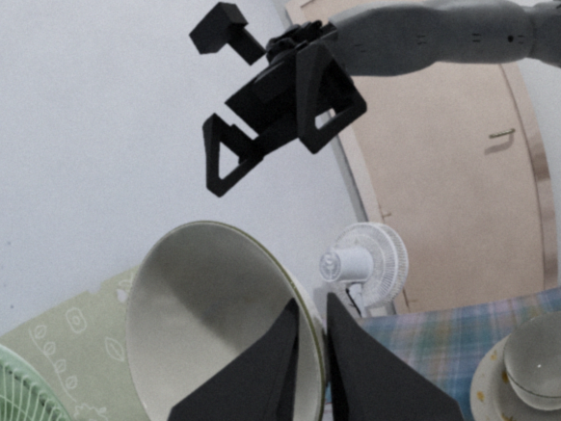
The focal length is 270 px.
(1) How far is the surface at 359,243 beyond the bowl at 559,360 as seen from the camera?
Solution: about 71.2 cm
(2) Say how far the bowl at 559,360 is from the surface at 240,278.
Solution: about 37.5 cm
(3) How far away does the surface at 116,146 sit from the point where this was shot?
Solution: about 49.7 cm
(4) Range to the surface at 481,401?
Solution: about 17.6 cm
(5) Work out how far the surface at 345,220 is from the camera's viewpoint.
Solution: about 128.0 cm
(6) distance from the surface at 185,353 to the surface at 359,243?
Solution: about 77.9 cm
